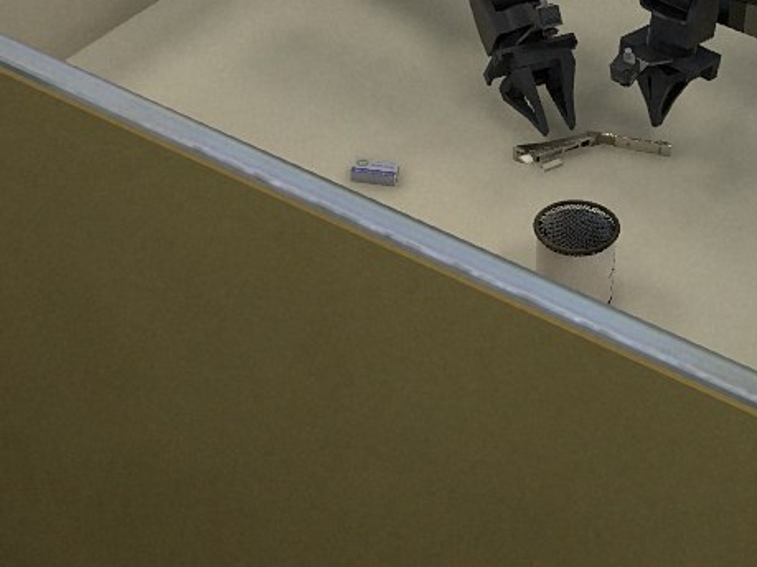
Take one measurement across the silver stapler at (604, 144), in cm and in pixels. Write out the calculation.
Real size ≈ 17.4 cm
Opposite edges: (513, 149), (663, 141)
Apparent size = √((663 - 513)² + (149 - 141)²) = 150 px
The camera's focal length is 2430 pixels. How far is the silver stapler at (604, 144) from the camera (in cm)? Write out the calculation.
Depth = focal length × real size / apparent size = 2430 × 17.4 / 150 = 281.9 cm
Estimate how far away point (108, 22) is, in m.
2.94
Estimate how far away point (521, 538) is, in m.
2.35
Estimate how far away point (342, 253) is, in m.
2.27
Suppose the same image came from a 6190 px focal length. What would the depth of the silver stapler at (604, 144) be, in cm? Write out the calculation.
Depth = focal length × real size / apparent size = 6190 × 17.4 / 150 = 718.0 cm
